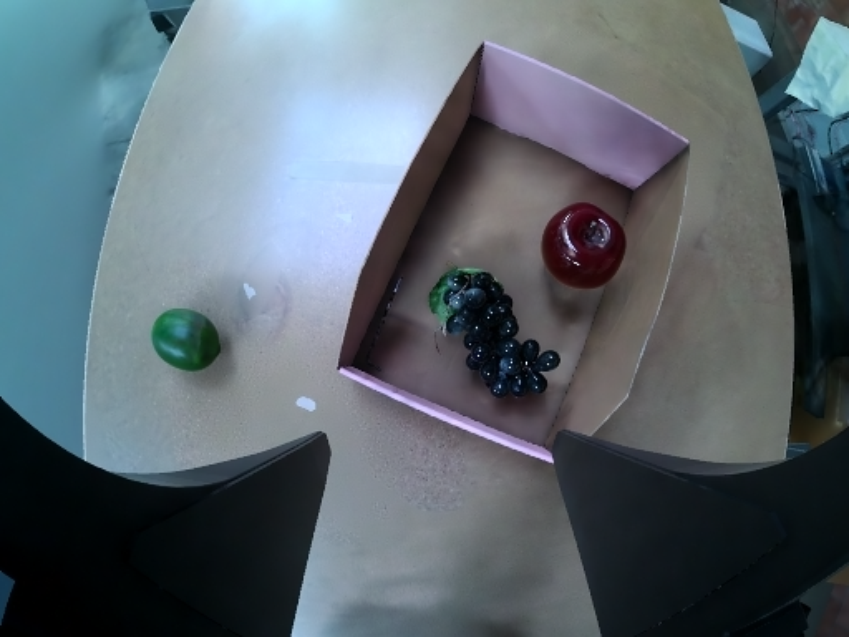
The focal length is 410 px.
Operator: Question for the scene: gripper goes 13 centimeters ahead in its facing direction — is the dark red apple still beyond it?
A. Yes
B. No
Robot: A
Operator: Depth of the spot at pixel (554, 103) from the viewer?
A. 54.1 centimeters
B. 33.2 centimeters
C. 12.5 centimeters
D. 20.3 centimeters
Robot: B
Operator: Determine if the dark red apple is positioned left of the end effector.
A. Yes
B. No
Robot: B
